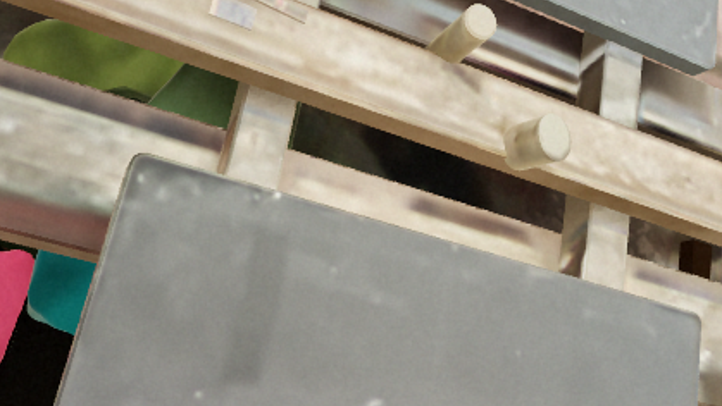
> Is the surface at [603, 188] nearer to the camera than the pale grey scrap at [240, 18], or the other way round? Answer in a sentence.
That would be the pale grey scrap at [240, 18].
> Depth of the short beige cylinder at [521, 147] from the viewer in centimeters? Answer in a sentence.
It's roughly 52 centimeters from the lens.
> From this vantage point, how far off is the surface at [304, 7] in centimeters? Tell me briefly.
Close to 50 centimeters.
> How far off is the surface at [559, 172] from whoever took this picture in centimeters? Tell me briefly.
Maybe 55 centimeters.
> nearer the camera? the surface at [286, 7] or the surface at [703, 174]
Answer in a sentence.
The closer one is the surface at [286, 7].
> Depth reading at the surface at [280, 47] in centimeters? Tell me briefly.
49 centimeters from the camera.
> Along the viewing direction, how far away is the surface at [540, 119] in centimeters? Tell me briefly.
Around 50 centimeters.
